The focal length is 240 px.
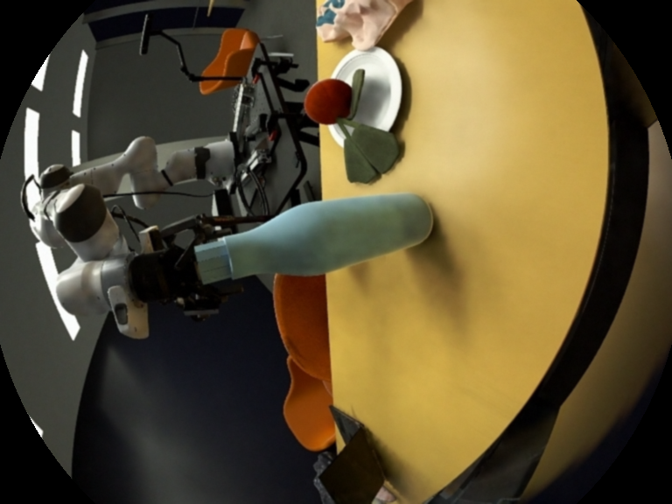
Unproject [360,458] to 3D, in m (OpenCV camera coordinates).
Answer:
(0.070, 0.585, 0.499)

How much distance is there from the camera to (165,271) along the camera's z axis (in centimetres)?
28.6

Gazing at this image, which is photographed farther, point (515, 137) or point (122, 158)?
point (122, 158)

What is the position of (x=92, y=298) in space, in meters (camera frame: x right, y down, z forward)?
(-0.358, 0.069, 0.217)

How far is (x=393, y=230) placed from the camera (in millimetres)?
237

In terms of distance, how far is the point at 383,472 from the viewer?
54.3 centimetres

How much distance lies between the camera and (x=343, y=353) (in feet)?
1.83

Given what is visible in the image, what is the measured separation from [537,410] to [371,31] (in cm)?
111.4

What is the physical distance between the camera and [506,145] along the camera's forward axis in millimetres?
180

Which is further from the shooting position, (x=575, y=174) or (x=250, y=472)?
(x=250, y=472)

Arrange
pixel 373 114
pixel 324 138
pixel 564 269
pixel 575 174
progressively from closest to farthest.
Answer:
pixel 575 174
pixel 564 269
pixel 373 114
pixel 324 138

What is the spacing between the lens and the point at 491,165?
0.659 ft

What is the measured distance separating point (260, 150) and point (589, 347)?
3.823 feet

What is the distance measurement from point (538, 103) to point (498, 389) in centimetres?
33.6

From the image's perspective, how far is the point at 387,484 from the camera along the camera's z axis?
0.55 m

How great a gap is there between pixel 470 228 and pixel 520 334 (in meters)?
0.14

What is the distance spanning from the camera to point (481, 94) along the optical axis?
0.593ft
